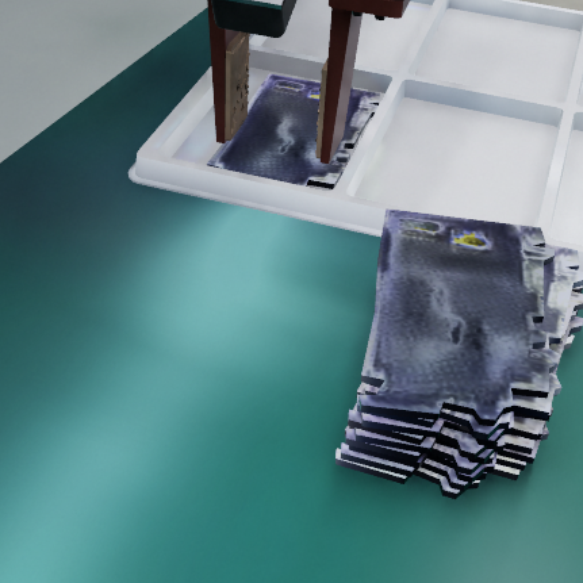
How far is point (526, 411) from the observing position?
285mm

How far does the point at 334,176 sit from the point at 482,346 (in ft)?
0.447

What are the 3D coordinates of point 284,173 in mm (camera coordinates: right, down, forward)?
(-3, -47, 413)

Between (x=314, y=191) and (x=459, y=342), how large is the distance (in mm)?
116

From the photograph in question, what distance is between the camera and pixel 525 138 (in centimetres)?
45.1

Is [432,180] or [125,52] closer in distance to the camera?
[432,180]

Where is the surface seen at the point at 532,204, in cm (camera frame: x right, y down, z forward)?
(9.6, -3.5, 41.0)

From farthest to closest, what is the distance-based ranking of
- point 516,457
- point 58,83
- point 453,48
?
point 58,83
point 453,48
point 516,457

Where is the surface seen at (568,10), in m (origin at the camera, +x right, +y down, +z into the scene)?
(0.146, -0.148, 0.541)

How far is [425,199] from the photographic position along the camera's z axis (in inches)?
16.12

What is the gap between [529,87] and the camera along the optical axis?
489mm

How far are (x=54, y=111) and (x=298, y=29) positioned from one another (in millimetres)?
1505

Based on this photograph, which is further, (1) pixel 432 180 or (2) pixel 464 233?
(1) pixel 432 180

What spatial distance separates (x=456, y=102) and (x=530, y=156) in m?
0.049

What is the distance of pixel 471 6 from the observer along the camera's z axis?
55.3 cm

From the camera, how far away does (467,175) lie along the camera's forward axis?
425 millimetres

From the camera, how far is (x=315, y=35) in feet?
1.711

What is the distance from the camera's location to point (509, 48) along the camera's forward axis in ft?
1.712

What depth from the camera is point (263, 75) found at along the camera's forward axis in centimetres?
48.5

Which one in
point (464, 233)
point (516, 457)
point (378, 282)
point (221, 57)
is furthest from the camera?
point (221, 57)

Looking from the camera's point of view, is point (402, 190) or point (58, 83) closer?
point (402, 190)

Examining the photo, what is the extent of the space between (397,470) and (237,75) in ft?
0.585

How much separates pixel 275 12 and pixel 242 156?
0.101 metres
